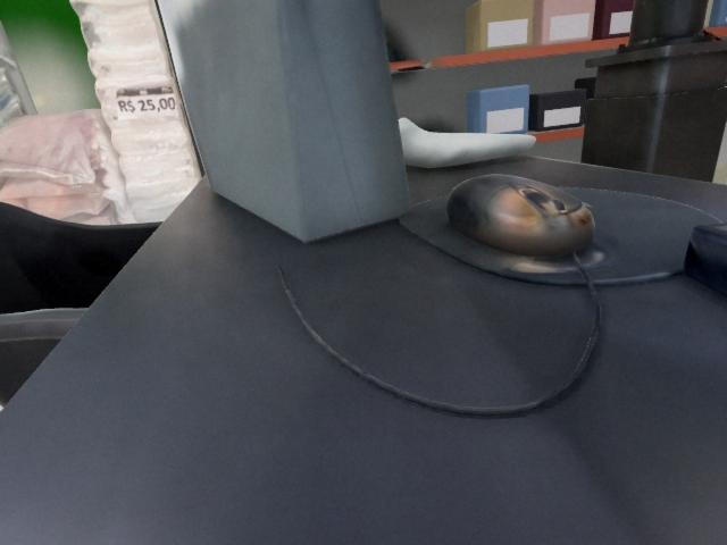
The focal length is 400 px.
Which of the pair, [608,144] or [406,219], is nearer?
[406,219]

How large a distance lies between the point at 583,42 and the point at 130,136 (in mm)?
1865

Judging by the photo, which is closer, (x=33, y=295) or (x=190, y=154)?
(x=33, y=295)

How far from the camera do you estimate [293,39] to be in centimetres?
25.5

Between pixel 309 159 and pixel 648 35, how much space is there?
69.4cm

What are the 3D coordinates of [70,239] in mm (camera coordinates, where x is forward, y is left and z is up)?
(978, 714, 82)

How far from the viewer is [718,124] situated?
664mm

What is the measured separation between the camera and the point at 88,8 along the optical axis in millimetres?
1331

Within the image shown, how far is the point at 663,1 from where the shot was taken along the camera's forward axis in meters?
0.62

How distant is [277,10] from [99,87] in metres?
1.54

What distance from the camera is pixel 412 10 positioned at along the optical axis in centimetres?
182.4

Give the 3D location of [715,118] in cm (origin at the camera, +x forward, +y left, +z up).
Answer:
(65.8, -57.7, 25.3)

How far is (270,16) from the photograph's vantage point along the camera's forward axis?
10.21 inches

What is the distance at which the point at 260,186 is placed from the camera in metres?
0.36

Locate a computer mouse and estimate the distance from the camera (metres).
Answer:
(546, 210), 0.210 metres

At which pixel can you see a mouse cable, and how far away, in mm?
(473, 411), 118 mm

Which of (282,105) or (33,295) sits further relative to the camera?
(33,295)

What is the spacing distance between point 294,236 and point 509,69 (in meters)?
2.09

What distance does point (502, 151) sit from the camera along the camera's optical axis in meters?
0.51
